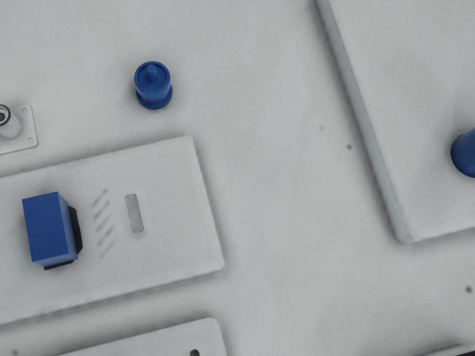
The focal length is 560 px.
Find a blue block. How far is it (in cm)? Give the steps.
Location: (45, 221)
Endpoints: (42, 194), (55, 264)
Apparent size = sqrt((55 - 42)**2 + (264 - 194)**2) = 71 px
Physical size ~ 2.5 cm
Depth = focal length * physical size / apparent size = 560 * 2.5 / 71 = 19.7 cm
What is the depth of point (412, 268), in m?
0.204
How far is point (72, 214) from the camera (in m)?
0.199
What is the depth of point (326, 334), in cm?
19.8
